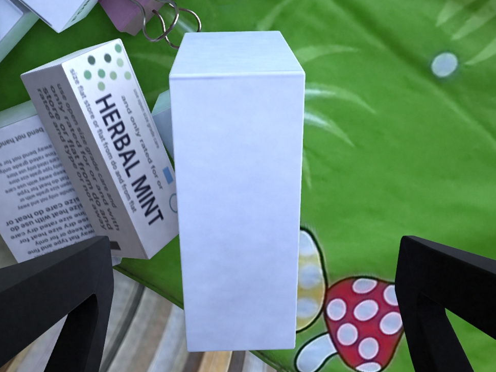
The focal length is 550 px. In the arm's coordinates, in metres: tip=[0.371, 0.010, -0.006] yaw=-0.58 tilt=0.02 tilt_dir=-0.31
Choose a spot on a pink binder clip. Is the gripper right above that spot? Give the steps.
Pink binder clip: pixel (124, 15)
Spot straight below the gripper: (250, 212)
Gap right in the image ≈ -0.043 m
Gap up in the image ≈ 0.041 m
Image right, in the arm's axes = (cos(yaw), sin(yaw)) = (cos(-0.58), sin(-0.58)) = (0.836, -0.548)
Image up, in the arm's axes = (-sin(yaw), cos(yaw)) = (0.548, 0.836)
Move = gap right × image right + gap up × image up = -0.043 × (0.836, -0.548) + 0.041 × (0.548, 0.836) = (-0.013, 0.058) m
Target = tip + move = (0.371, 0.010) + (-0.013, 0.058) = (0.358, 0.068) m
Distance to move = √((-0.013)² + 0.058²) = 0.059 m
Lined up (within 0.02 m)? 0.059 ≥ 0.02, so no
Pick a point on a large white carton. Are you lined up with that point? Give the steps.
Large white carton: pixel (241, 239)
Spot straight below the gripper: (250, 212)
Gap right in the image ≈ -0.002 m
Gap up in the image ≈ -0.007 m
Image right, in the arm's axes = (cos(yaw), sin(yaw)) = (cos(-0.58), sin(-0.58)) = (0.836, -0.548)
Image up, in the arm's axes = (-sin(yaw), cos(yaw)) = (0.548, 0.836)
Move = gap right × image right + gap up × image up = -0.002 × (0.836, -0.548) + (-0.007) × (0.548, 0.836) = (-0.006, -0.005) m
Target = tip + move = (0.371, 0.010) + (-0.006, -0.005) = (0.365, 0.005) m
Distance to move = √((-0.006)² + (-0.005)²) = 0.008 m
Lined up (within 0.02 m)? 0.008 < 0.02, so yes
